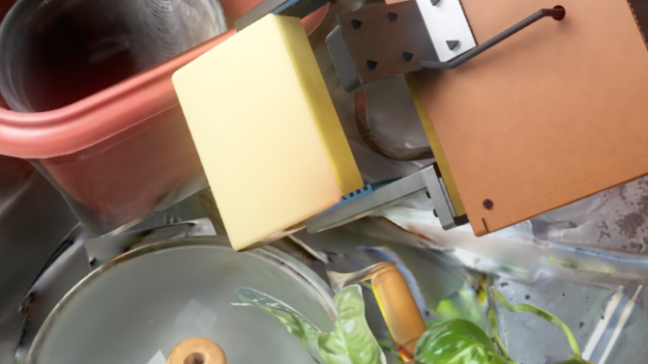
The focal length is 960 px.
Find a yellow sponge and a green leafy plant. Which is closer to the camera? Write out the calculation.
Yellow sponge: pixel (240, 95), depth ≈ 43.2 cm
Green leafy plant: pixel (350, 341), depth ≈ 58.1 cm
Comparison: 43.2 < 58.1
Closer to the camera: yellow sponge
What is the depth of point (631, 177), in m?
0.32
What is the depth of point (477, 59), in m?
0.35
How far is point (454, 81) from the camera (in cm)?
35.8
